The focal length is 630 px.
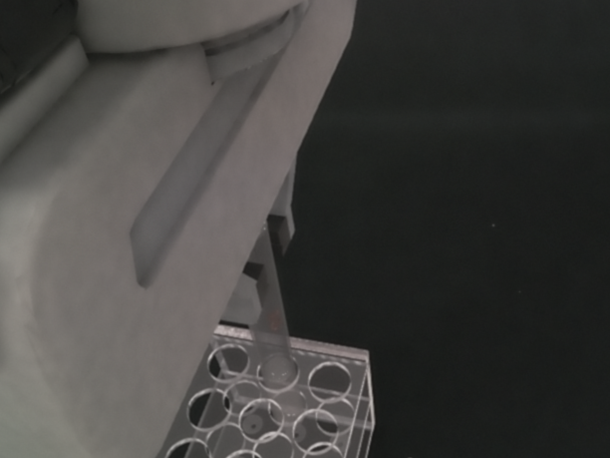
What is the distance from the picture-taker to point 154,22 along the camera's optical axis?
11.7cm

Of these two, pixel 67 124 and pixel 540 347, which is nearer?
pixel 67 124

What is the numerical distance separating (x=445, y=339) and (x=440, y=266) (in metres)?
0.056

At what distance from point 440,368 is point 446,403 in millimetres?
22

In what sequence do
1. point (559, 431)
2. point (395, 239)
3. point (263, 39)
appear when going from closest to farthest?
point (263, 39) → point (559, 431) → point (395, 239)

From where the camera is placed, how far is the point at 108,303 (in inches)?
4.54

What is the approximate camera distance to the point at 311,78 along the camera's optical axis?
211 millimetres

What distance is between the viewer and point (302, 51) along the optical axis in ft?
0.656

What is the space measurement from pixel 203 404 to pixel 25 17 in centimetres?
29.3

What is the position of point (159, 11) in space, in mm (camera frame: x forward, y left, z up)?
(116, 26, 39)

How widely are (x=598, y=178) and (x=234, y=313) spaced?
0.337m

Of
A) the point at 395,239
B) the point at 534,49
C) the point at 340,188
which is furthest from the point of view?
the point at 534,49

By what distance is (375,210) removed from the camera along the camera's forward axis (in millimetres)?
454

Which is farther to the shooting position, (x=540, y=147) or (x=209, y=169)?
(x=540, y=147)

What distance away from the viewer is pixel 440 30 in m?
0.608

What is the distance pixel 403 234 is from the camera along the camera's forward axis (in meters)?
0.434

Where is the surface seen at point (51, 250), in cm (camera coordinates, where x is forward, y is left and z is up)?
(10.0, 3.9, -0.3)

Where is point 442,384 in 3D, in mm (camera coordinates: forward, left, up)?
(354, -78, -89)

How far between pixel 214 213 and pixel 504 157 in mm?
371

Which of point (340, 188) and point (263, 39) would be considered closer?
point (263, 39)

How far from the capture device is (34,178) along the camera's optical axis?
0.102 meters

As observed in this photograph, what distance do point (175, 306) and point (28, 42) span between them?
0.061 meters

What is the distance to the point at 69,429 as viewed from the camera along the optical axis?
11.6cm
